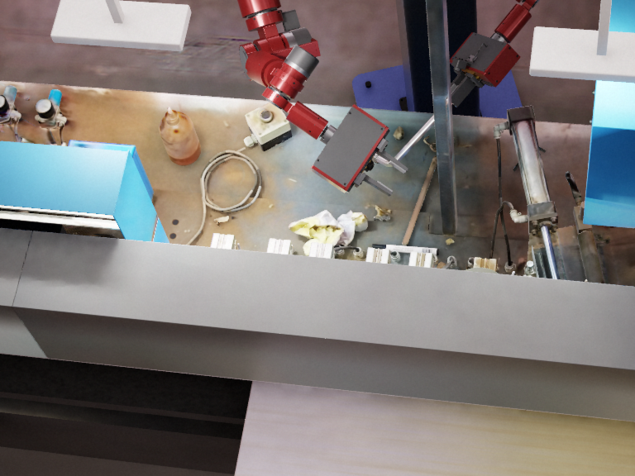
Estimate how far from the lens the pneumatic cylinder located at [534, 190] is.
9.6 feet
Okay, the grey steel post located at [433, 8] versus the squeeze bottle located at [181, 153]: which one's closer to the camera?
The grey steel post
Let me check the distance from the coiled grey cable located at [202, 183] to the push button box located at [266, 117].
0.7 feet
distance from camera to the flat wooden stick located at [427, 185]?
10.7 feet
What's the camera depth reading for the coiled grey cable located at [202, 183]?
10.9 feet
